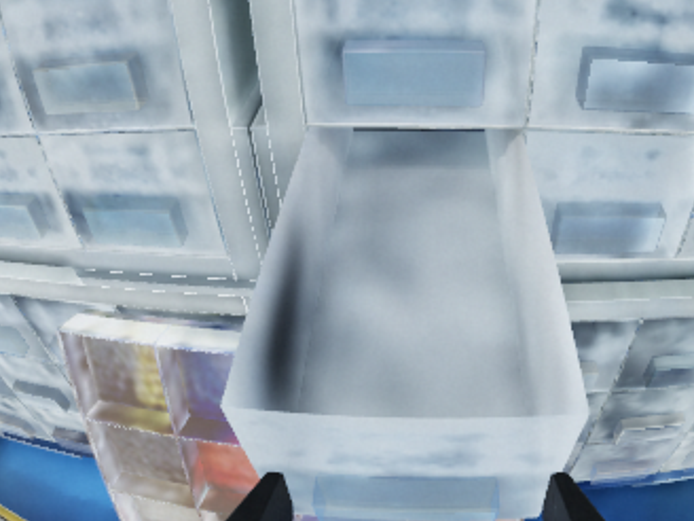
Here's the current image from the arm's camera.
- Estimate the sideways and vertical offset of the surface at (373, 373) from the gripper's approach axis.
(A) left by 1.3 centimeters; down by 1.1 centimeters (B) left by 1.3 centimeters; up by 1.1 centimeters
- A
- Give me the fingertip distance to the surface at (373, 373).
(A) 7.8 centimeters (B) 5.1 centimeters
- B
